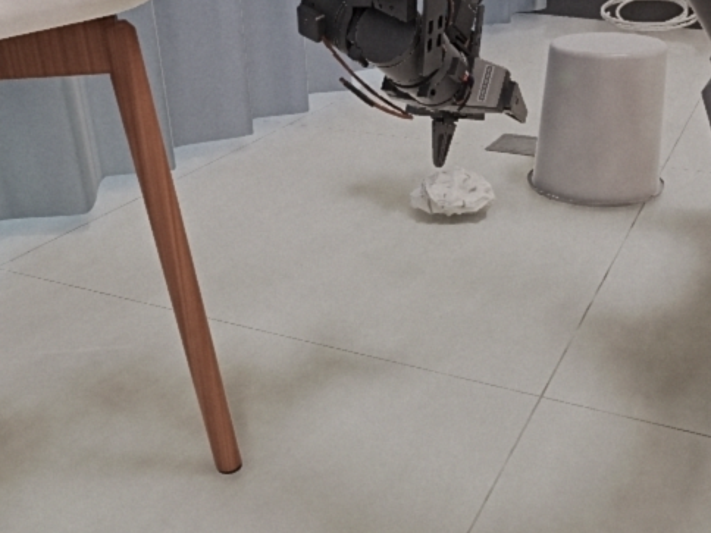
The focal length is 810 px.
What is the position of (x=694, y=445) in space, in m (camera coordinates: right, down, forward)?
(0.322, 0.171, 0.758)

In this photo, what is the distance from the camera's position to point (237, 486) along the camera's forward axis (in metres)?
0.737

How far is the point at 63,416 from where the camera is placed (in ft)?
2.785

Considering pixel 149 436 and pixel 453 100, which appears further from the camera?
pixel 149 436

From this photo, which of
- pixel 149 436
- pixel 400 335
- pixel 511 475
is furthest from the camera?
pixel 400 335

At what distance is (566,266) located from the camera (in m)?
1.118

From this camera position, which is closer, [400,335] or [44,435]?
[44,435]

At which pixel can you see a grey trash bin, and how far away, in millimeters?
(598, 127), 1267 millimeters

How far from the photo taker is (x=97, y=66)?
1.954 ft

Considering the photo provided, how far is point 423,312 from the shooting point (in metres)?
1.018

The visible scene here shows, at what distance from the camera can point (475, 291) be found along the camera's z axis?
3.484 ft

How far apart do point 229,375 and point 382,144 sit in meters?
0.861

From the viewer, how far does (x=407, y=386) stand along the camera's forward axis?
34.22 inches

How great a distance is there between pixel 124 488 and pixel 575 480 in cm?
40.8

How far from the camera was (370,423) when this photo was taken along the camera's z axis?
32.01 inches

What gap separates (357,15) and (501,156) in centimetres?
92.1

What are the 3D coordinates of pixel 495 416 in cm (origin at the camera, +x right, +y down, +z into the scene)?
(14.2, 15.2, 81.5)

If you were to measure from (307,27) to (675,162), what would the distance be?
1010 mm
